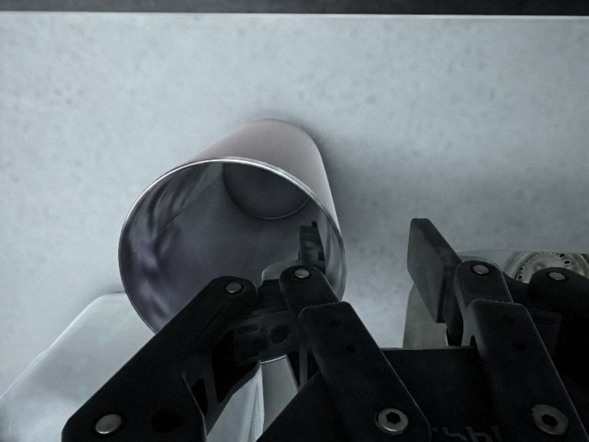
If I'm looking through this camera, how far away is the spot at (138, 61)?
Answer:
~286 mm.
If I'm looking through this camera, how far away is the spot at (261, 84)?
Answer:
~287 mm.
If I'm looking through this camera, how far away is the spot at (519, 4)?
Answer:
~1035 mm.
If I'm looking through this camera, how far away is the spot at (386, 292)?
Answer:
~336 mm.
If I'm looking through this camera, how far away is the spot at (266, 173)?
Answer:
~299 mm.
If I'm looking through this camera, how far away is the spot at (106, 238)?
Answer:
~334 mm.
